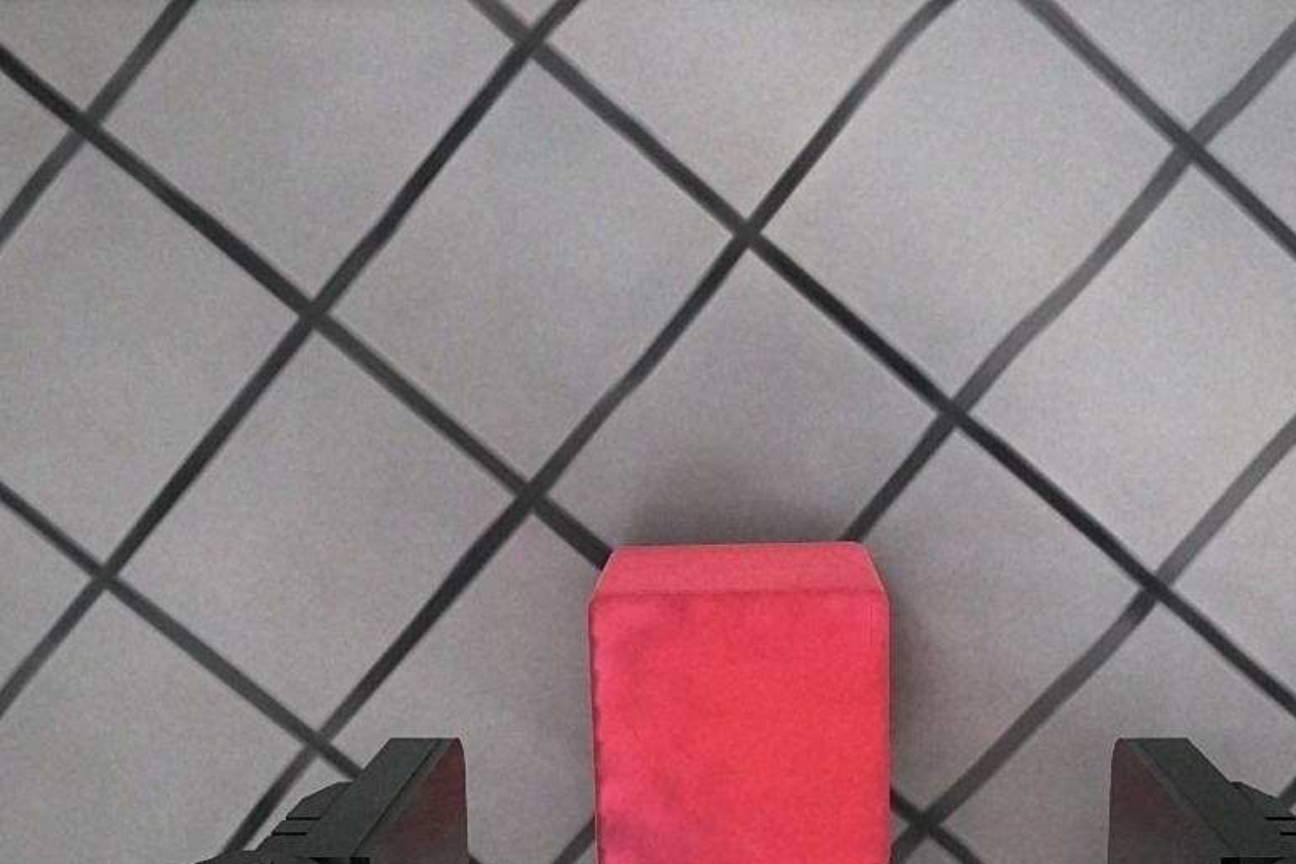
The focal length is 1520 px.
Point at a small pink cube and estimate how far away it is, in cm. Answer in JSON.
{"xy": [725, 637], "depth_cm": 17.9}
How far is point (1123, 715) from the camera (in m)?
0.220
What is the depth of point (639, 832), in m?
0.183
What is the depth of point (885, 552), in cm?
21.5
